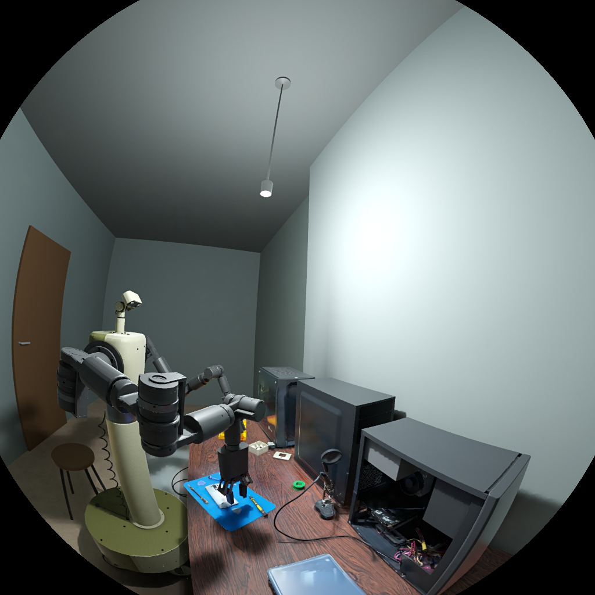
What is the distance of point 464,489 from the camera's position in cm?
21.8

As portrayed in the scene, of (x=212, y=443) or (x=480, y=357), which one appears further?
(x=212, y=443)

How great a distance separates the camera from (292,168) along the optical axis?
1763 millimetres

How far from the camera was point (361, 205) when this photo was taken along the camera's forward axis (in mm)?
1049

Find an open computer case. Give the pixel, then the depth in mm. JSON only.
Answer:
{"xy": [463, 481], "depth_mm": 231}

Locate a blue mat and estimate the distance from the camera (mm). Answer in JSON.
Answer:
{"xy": [246, 515], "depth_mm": 495}

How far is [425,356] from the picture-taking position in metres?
0.649

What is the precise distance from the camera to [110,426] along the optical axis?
1.962 ft

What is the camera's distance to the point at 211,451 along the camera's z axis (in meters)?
0.896

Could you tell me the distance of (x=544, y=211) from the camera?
295 millimetres

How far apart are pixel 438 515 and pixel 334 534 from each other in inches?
14.26

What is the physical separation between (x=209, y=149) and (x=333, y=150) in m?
0.954

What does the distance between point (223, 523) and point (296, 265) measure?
7.049 feet

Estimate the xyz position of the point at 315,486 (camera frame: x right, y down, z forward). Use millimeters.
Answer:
(71, 733, 689)

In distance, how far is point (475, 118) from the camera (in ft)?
1.401

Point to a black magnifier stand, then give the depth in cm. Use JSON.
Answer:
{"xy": [326, 512], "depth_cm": 51.6}

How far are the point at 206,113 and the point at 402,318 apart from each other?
64.65 inches

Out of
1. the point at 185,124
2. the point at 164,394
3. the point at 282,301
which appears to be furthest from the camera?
the point at 282,301

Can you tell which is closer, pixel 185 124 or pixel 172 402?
pixel 172 402

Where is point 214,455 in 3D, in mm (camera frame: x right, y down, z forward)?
(-390, 738, 864)
